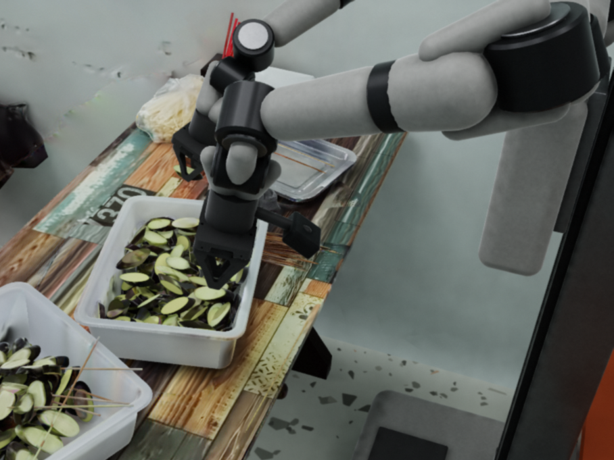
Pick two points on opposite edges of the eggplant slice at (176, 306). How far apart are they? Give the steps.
True size ≈ 5.0 cm
Edge pixels: (163, 313), (193, 298)
Size in the image = sqrt((193 - 163)^2 + (313 - 298)^2) = 34 px
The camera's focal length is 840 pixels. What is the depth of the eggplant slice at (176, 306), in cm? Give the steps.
Distance from the camera = focal length * true size / size in the image = 840 * 5.0 / 34 = 123.5 cm
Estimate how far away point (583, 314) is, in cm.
126.1
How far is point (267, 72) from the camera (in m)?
1.805
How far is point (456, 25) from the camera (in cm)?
69.0
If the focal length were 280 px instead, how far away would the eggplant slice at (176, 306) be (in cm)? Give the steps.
Distance from the camera = focal length * true size / size in the image = 280 * 5.0 / 34 = 41.2 cm
